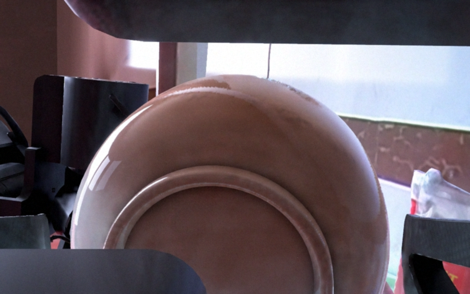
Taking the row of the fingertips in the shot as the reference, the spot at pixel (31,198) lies above it.
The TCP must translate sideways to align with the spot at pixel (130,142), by 29 millimeters to the left.
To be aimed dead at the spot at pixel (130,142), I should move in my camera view up.
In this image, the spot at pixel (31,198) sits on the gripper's left.
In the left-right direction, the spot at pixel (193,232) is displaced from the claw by 9 millimeters to the left.
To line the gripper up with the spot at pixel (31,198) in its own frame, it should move 131 millimeters to the left and 55 millimeters down.
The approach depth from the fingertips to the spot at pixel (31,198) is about 179 millimeters.
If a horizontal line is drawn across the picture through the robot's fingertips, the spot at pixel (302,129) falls above it.
